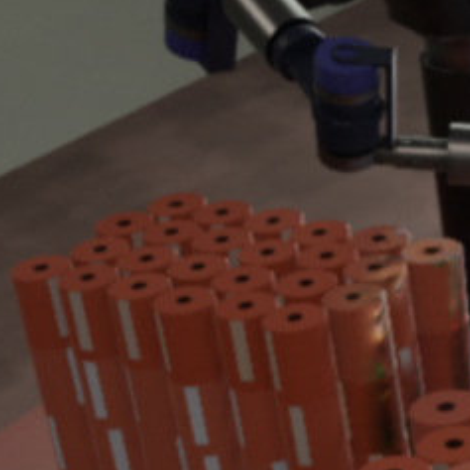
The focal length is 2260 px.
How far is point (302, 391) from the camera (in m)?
2.737
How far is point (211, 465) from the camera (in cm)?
288.3
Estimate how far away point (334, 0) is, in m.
3.057
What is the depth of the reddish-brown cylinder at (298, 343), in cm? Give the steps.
True size ≈ 12.5 cm
Edges: (291, 303), (310, 404)
Apparent size = √((310 - 291)² + (404 - 303)²) = 103 px
Distance = focal length · true size / apparent size = 2260 · 12.5 / 103 = 274.3 cm
